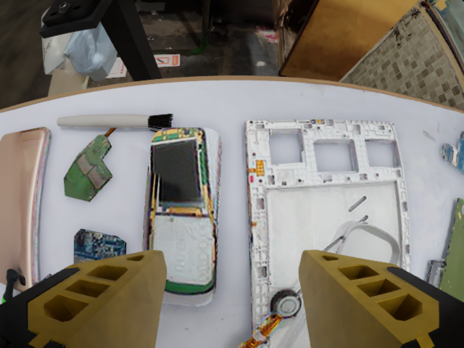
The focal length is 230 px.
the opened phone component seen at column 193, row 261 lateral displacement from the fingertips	Left by 24 mm
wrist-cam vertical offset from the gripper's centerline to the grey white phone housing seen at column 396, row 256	Down by 38 mm
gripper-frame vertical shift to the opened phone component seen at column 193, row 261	Down by 34 mm
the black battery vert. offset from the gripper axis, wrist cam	Down by 53 mm
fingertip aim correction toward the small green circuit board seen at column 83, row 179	Left by 114 mm, up by 5 mm
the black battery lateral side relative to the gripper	Right
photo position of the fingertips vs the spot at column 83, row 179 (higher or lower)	Lower
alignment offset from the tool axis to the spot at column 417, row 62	Right by 329 mm, up by 140 mm
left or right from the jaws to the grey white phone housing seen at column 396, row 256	Right
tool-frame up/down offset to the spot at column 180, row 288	Down by 49 mm
